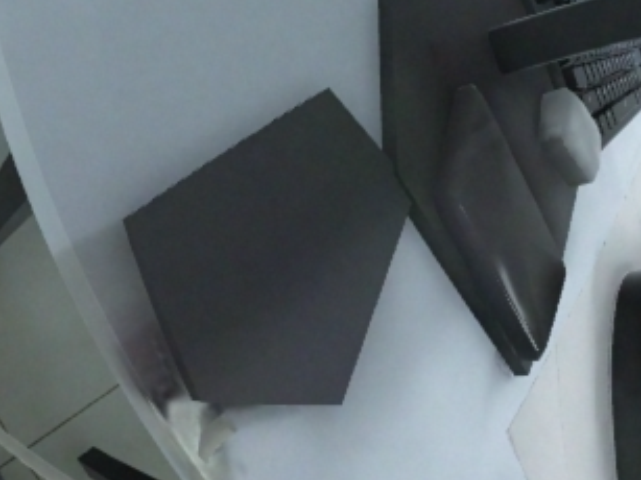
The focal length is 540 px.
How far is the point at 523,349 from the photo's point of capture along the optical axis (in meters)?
0.209

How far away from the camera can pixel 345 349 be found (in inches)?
6.01

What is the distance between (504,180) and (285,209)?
0.107m

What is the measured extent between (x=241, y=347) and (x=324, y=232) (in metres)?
0.043

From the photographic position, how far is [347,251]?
16.0cm

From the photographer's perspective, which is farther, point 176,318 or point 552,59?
point 552,59

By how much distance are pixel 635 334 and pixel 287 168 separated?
26.4 cm

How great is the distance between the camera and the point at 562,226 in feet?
0.884

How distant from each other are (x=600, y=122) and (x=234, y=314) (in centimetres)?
29.6

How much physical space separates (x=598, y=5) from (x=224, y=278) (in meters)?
0.198

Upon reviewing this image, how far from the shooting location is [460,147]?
19.5 centimetres

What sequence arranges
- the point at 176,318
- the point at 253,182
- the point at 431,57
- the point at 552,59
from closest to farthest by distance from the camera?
the point at 176,318, the point at 253,182, the point at 431,57, the point at 552,59

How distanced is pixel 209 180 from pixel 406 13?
0.118 metres

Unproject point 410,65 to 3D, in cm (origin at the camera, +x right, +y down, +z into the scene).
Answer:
(3.3, -6.6, 19.5)

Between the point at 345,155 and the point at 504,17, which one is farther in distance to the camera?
the point at 504,17

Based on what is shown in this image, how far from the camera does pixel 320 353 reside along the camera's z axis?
0.480 feet

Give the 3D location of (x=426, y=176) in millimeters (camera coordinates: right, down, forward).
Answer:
(38, -23, 190)

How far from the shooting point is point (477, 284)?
201 mm

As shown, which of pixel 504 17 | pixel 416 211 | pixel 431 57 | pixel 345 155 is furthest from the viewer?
pixel 504 17

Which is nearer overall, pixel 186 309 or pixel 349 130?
pixel 186 309

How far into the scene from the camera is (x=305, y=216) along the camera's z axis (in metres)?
0.151

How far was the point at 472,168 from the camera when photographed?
19.4cm

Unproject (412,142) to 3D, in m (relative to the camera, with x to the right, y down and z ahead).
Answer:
(0.032, -0.034, 0.188)
